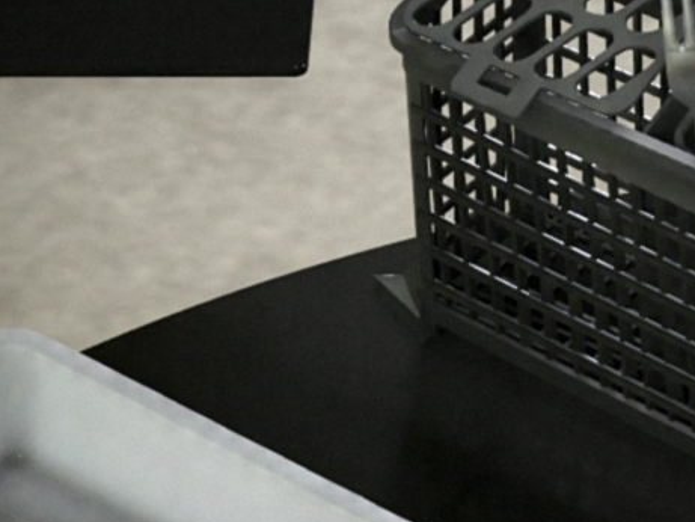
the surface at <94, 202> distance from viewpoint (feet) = 10.4
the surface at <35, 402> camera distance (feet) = 6.0
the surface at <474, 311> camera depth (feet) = 6.1
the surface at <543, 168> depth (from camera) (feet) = 5.9
